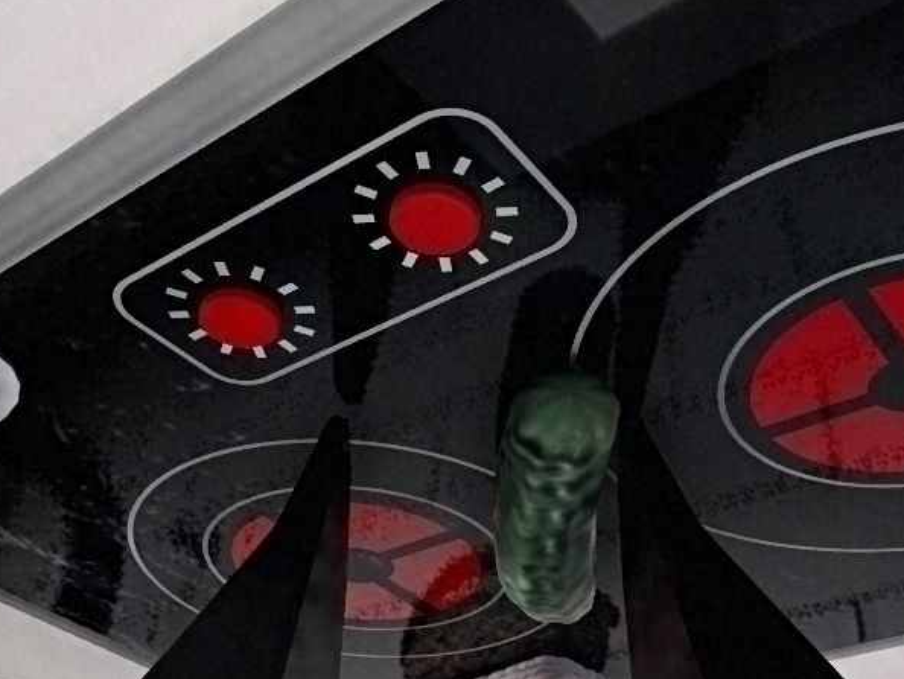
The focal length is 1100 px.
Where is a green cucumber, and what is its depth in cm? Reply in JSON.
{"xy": [544, 512], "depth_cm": 16.9}
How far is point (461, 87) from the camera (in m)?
0.13
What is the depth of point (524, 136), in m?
0.14
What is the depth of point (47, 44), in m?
0.13
